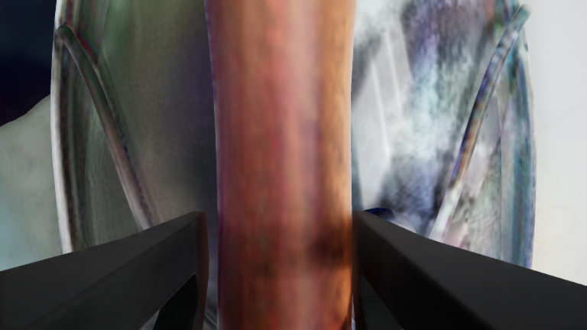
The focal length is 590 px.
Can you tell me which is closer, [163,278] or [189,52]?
[163,278]

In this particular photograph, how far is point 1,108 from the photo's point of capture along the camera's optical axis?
0.767 ft

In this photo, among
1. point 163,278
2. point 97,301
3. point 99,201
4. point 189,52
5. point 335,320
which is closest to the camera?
point 97,301

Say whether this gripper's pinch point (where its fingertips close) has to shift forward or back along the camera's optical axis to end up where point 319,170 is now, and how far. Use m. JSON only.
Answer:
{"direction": "back", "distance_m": 0.022}

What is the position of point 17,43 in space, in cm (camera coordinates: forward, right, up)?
(22.6, -10.5, 4.6)

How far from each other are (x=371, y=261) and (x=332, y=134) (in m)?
0.022

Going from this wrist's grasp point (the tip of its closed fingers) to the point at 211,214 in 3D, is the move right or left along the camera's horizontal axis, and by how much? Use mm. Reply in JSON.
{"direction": "left", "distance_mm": 23}

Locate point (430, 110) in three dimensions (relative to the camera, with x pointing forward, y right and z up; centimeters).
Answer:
(18.4, 4.3, 1.7)

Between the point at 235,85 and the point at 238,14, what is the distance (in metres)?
0.011

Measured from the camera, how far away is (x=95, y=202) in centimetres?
21.0

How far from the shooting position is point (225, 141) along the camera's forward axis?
0.336 feet

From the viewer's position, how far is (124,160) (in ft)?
0.618

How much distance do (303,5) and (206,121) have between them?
0.093 m

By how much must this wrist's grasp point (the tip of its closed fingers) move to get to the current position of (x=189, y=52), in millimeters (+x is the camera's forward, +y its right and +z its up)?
(57, -29, 50)

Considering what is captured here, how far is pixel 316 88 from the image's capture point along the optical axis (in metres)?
0.098

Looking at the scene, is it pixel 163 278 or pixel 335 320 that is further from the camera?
pixel 335 320

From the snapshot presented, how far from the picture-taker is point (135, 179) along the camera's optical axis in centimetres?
19.4

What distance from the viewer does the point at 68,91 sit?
0.203 meters

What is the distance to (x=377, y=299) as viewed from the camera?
109mm

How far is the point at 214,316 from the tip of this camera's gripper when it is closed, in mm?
84

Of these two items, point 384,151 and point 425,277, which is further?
point 384,151

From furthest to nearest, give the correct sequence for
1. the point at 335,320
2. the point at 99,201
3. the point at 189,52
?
the point at 99,201, the point at 189,52, the point at 335,320

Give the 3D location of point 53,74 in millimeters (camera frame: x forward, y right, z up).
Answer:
(199, -80, 30)

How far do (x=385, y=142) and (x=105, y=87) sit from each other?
9.5 cm

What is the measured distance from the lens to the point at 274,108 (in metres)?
0.097

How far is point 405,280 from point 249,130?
0.039 meters
